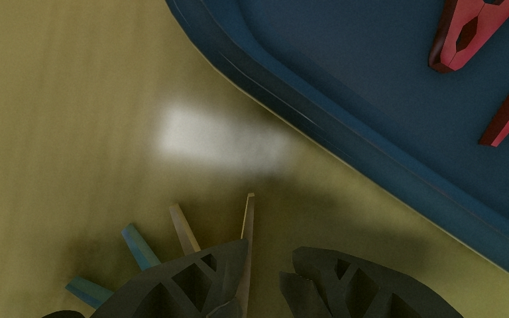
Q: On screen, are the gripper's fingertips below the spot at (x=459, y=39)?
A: Yes.
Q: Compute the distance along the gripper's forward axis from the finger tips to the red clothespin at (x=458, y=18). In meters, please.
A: 0.038 meters.
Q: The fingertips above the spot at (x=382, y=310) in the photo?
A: Yes.
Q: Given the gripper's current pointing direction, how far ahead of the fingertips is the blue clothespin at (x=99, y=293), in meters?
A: It's 0.019 meters.
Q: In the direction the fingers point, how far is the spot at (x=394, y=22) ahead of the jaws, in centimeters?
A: 4.7 centimeters ahead.
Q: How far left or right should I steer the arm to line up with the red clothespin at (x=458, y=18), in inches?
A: Looks like 2.5 inches to the right.
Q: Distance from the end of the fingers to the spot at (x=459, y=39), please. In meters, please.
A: Roughly 0.108 meters.
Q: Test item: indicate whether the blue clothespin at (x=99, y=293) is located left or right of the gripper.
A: From what I can see, left.
